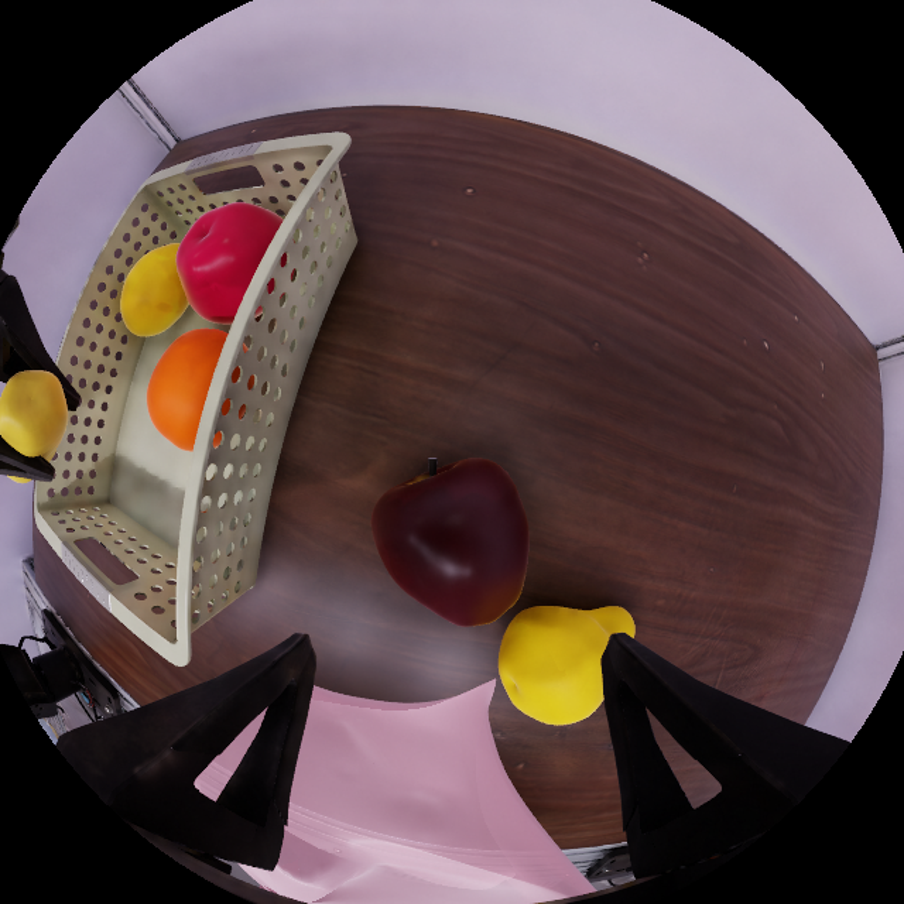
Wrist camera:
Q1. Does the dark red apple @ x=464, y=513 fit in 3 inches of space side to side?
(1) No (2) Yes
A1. (2) Yes

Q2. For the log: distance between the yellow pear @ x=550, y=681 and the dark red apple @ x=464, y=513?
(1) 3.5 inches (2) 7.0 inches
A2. (1) 3.5 inches

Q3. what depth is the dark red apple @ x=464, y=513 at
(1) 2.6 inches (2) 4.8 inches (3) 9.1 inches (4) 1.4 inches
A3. (2) 4.8 inches

